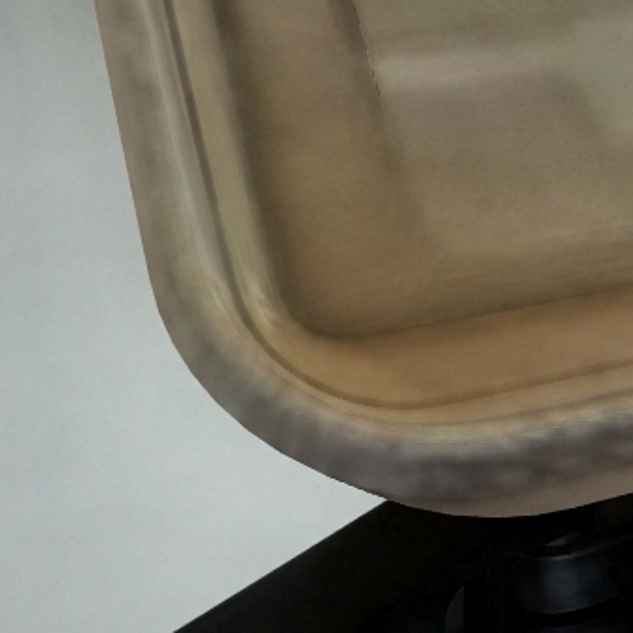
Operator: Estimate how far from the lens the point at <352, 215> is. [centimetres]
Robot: 13.8
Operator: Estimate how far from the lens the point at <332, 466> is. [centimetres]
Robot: 9.4
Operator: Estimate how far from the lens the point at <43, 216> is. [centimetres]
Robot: 19.2
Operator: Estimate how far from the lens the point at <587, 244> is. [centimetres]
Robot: 14.1
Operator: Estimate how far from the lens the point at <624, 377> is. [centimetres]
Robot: 10.5
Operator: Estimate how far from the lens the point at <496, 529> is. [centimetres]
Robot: 10.7
